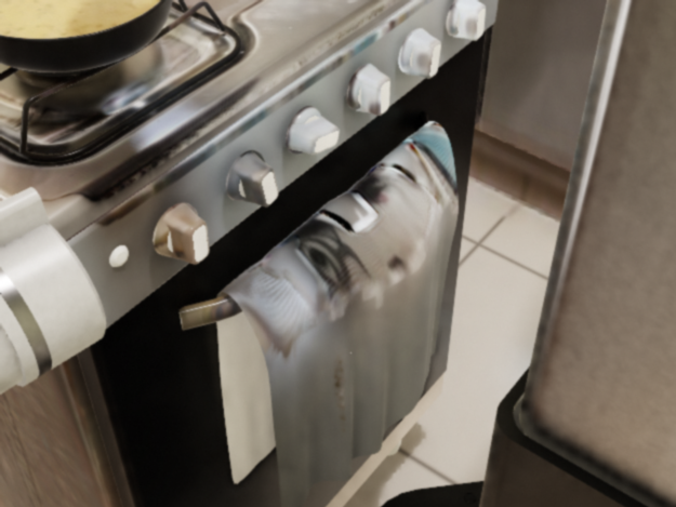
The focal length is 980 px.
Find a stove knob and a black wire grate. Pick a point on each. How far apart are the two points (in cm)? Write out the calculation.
Stove knob: pixel (173, 227), depth ≈ 59.6 cm
Black wire grate: pixel (55, 157), depth ≈ 57.4 cm
Gap across the image ≈ 7.6 cm
Depth gap = 59.6 − 57.4 = 2.2 cm
Total distance = √(gap across the image² + depth gap²) = √(7.6² + 2.2²) = 7.9 cm
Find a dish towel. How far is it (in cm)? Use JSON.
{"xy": [327, 307], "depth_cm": 74.7}
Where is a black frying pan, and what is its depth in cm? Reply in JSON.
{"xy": [103, 49], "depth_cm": 56.9}
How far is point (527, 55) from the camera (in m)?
1.521
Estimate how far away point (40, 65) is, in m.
0.567
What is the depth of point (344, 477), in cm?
91.0
